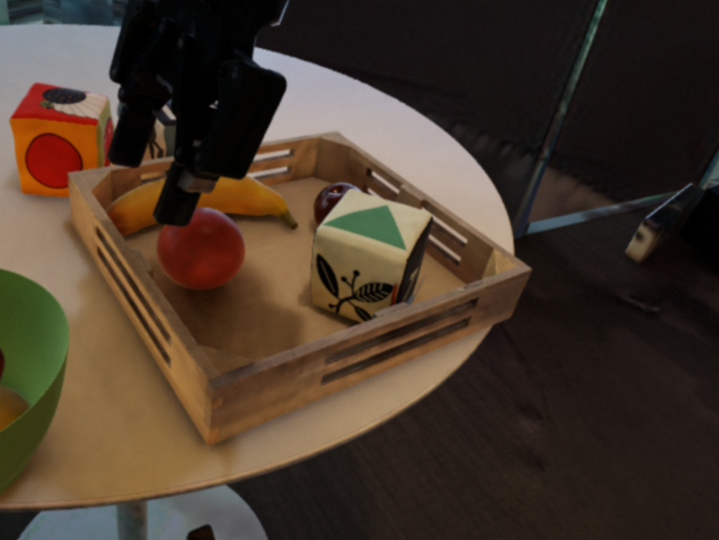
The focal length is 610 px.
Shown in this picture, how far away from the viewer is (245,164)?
1.028ft

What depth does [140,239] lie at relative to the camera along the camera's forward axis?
534mm

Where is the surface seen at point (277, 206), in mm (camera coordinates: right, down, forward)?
(-81, -63, 588)

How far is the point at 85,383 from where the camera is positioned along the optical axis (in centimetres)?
40.1

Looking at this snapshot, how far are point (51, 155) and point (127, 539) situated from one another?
2.803 ft

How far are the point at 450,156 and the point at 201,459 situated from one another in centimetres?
56.4

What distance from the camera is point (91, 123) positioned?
0.54m

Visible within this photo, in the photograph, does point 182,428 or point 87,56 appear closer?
point 182,428

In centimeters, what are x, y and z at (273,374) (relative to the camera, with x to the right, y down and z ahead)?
(-5.5, 6.6, 38.0)

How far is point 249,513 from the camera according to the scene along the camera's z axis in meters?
1.47

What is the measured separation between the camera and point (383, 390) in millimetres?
455

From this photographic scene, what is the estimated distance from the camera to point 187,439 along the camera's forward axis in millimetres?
383

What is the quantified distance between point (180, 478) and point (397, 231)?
238 mm

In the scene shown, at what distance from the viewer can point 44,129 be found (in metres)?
0.53

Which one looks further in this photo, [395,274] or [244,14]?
[395,274]

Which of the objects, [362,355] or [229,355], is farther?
[362,355]

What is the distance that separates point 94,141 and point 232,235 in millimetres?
189
